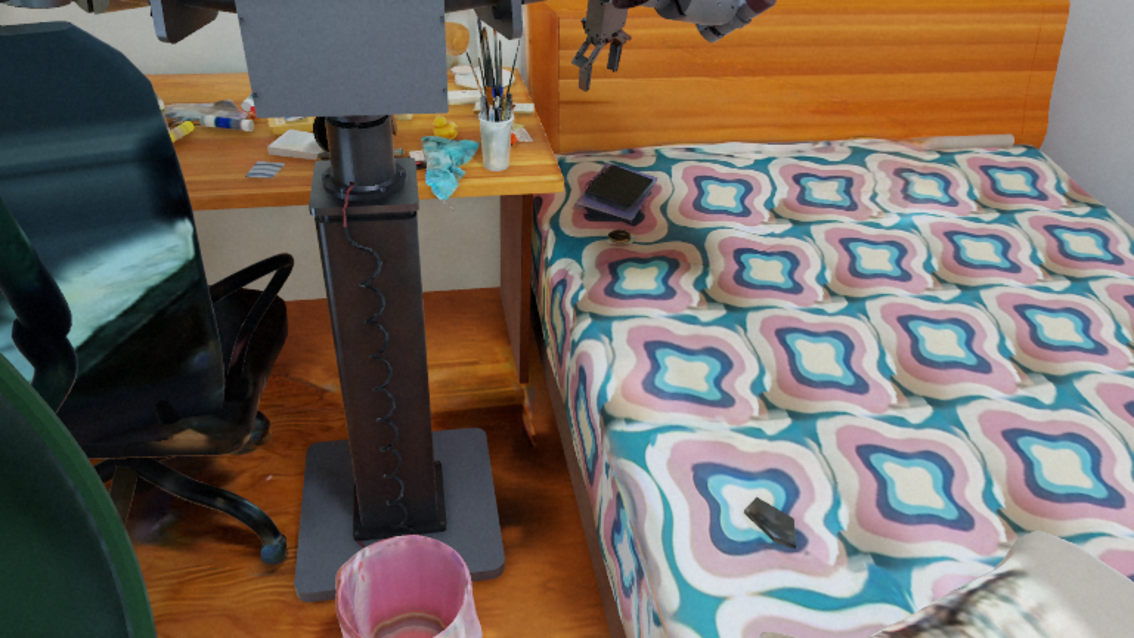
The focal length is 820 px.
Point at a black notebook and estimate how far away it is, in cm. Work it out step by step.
Location: (620, 191)
Edge pixels: (593, 178), (642, 196)
Size in pixels = sqrt((642 - 593)^2 + (196 - 178)^2) = 52 px
Actual size ≈ 13.0 cm
Depth = focal length * actual size / size in pixels = 820 * 13.0 / 52 = 205.0 cm
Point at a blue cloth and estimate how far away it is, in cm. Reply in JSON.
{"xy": [440, 161], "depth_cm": 161.4}
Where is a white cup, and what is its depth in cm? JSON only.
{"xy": [495, 155], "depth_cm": 162.9}
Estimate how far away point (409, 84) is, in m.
1.18
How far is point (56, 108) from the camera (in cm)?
101.9
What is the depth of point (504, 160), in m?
1.64
